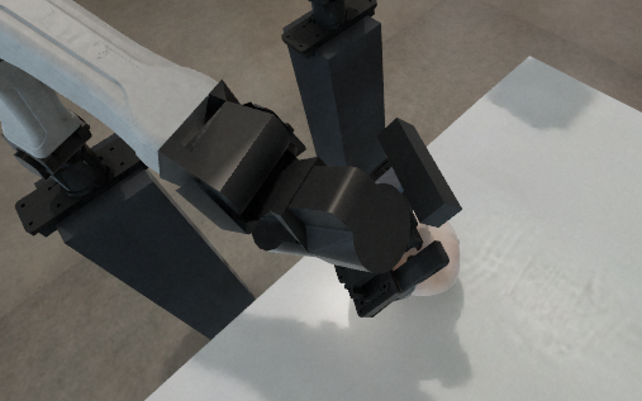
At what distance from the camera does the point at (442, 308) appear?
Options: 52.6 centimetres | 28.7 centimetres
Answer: 52.6 centimetres
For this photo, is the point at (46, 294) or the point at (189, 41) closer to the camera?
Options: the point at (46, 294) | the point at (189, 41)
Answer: the point at (46, 294)
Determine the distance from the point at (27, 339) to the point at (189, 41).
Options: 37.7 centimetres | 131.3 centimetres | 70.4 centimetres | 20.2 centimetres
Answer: 131.3 centimetres
